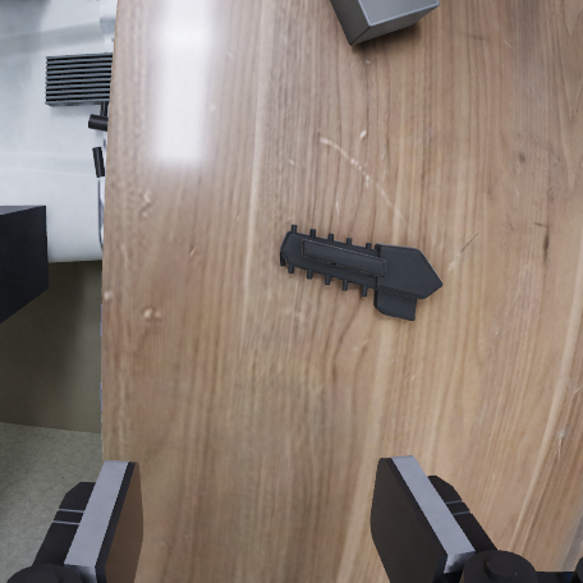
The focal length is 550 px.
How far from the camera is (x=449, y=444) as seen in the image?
1.469 feet

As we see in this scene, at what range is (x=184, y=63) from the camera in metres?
0.355

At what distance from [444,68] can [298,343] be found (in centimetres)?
23.3

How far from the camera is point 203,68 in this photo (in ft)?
1.174

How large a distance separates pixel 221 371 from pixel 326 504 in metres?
0.151

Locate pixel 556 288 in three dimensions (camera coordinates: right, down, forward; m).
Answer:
(0.224, 0.000, 0.432)

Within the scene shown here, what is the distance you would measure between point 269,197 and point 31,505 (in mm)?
891

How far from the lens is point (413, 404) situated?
434 mm

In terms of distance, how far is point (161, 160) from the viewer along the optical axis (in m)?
0.368

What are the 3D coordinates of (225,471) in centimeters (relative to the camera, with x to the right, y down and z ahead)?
(-5.0, 14.4, 42.5)

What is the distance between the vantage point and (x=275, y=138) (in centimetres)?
37.5

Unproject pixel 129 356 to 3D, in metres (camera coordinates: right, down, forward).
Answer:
(-0.118, 0.049, 0.395)

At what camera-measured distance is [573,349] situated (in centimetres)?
44.7

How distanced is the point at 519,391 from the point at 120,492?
0.422m

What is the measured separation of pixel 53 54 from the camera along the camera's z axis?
0.801 meters

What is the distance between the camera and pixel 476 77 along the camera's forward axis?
38.5cm

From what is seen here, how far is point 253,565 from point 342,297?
0.826ft
